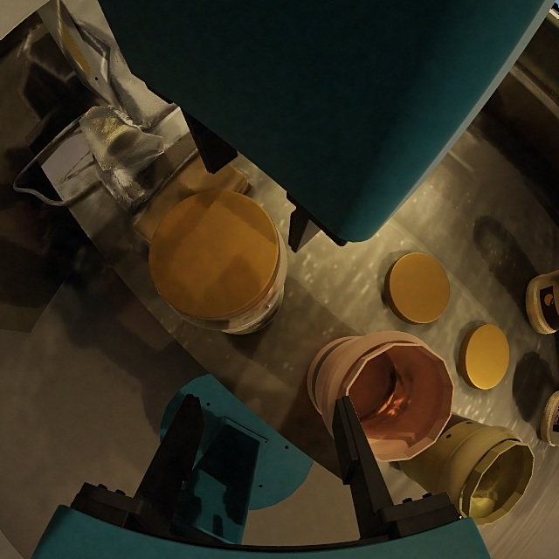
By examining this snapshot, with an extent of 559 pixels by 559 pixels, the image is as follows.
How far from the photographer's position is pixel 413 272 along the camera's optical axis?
12.44 inches

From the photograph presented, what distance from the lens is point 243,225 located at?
0.591ft

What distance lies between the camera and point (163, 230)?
180 millimetres

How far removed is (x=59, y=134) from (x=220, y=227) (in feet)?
1.630

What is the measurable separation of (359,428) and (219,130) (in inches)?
5.20

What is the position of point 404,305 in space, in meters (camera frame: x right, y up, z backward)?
(0.150, -0.031, -0.307)

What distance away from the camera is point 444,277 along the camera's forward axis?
0.315m

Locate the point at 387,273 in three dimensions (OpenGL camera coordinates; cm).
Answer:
(13.5, 0.7, -32.9)

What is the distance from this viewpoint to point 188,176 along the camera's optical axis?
1.089 ft

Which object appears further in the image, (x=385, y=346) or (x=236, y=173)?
(x=236, y=173)

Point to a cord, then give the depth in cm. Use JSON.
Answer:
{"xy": [51, 201], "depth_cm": 35.7}

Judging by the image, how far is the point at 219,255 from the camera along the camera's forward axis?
17.5 cm

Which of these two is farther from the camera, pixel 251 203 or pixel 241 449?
pixel 241 449

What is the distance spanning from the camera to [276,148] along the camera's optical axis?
0.063 meters

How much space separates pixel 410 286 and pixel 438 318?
0.183 feet

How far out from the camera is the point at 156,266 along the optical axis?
0.173 metres

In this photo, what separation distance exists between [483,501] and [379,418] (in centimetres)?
16.4
